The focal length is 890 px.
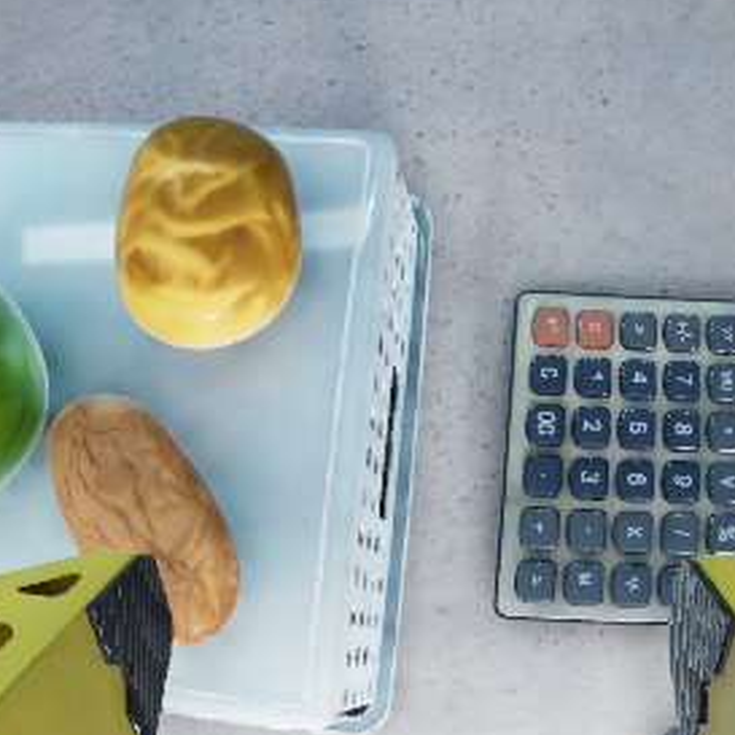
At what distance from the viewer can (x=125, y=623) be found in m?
0.09

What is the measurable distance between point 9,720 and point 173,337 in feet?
0.76

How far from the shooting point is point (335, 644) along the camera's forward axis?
0.963 feet

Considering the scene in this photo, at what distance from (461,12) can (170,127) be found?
0.24m

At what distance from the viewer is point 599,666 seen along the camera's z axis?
0.36 m

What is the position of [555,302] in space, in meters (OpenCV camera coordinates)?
(0.084, -0.028, 0.390)

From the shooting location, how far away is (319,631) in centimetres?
29.3

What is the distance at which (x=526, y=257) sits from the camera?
415mm

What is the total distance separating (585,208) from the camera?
1.375 feet

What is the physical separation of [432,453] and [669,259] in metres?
0.15

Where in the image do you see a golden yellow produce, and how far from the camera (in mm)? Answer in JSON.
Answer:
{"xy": [195, 211], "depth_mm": 280}

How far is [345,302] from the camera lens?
0.33 m

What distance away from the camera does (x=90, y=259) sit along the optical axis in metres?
0.34

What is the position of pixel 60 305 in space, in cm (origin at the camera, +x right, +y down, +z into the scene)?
(-12.2, -2.2, 34.0)

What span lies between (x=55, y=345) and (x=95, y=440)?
81 mm
